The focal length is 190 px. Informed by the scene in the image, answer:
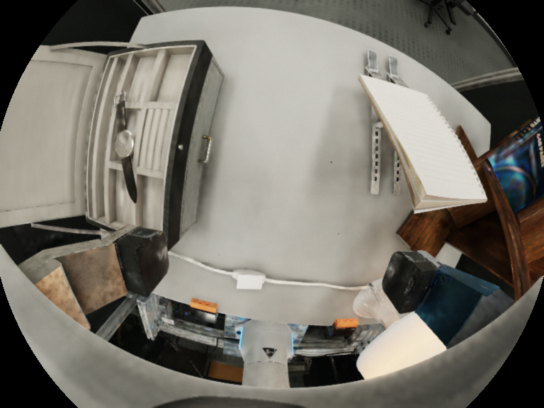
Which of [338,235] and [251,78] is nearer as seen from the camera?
[251,78]

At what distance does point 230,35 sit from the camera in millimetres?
235

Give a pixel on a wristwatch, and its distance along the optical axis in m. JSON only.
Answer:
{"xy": [125, 148], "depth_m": 0.176}

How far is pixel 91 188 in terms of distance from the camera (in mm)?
194

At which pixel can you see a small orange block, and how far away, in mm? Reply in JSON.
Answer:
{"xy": [214, 308], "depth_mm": 341}

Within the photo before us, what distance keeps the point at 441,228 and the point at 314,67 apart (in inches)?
16.30

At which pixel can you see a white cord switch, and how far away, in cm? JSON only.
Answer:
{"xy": [248, 282], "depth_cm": 31.3}

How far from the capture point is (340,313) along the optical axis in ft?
1.20

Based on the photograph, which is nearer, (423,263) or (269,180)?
(423,263)

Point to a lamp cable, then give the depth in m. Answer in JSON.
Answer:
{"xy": [283, 282], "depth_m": 0.329}

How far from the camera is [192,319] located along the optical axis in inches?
47.08

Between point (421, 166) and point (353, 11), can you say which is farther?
point (353, 11)

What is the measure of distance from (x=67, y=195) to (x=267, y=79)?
0.35 metres

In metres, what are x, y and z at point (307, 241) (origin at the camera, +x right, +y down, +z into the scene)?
(0.061, 0.064, 0.322)

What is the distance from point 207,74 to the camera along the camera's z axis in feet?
0.64

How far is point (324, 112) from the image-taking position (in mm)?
271

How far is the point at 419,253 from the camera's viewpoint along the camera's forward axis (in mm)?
54

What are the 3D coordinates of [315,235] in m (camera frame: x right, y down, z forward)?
(0.074, 0.053, 0.319)

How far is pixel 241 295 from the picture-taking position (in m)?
0.35

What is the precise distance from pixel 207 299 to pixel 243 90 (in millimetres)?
395

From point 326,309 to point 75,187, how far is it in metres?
0.51
